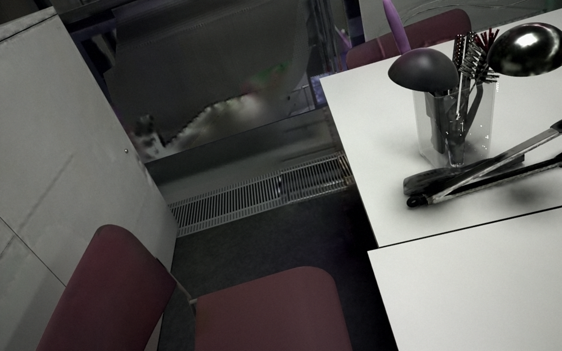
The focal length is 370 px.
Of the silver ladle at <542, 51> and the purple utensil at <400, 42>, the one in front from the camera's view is the silver ladle.
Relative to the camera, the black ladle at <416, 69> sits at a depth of 480 mm.
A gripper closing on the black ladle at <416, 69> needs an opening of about 87 mm.
